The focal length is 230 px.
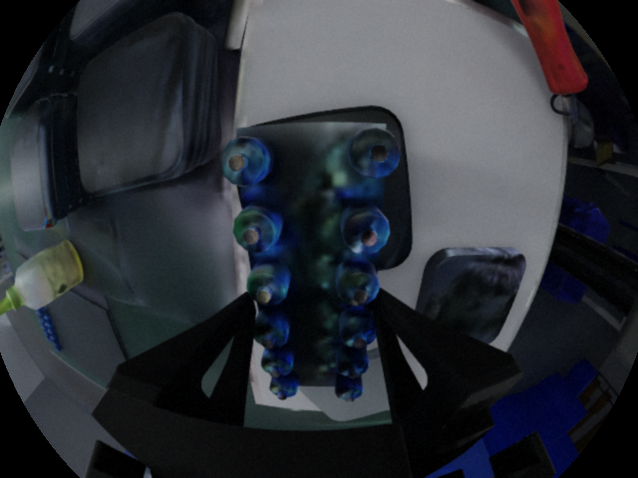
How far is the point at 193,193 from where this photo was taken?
169 millimetres

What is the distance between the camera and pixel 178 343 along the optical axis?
0.185 ft

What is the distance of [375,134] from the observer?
0.073 m

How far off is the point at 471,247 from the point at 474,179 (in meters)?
0.058

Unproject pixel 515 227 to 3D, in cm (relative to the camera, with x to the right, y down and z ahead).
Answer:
(18.6, -1.1, 16.5)

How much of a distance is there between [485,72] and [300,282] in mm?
216

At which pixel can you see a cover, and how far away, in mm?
(116, 137), 102 mm

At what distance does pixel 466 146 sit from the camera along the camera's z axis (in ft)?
0.477

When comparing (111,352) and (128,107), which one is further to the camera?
(111,352)

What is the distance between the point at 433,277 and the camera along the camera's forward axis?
168 millimetres

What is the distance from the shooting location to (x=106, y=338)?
23.8cm

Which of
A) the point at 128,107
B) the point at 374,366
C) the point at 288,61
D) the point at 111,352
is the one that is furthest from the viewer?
the point at 111,352

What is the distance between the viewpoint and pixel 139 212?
17.4 centimetres

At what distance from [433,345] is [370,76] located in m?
0.163

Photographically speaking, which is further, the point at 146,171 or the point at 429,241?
the point at 429,241

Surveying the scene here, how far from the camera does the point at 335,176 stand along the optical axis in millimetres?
93

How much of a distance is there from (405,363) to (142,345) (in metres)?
0.338

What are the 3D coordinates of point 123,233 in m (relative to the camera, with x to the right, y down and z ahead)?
(-0.203, -0.006, 0.182)
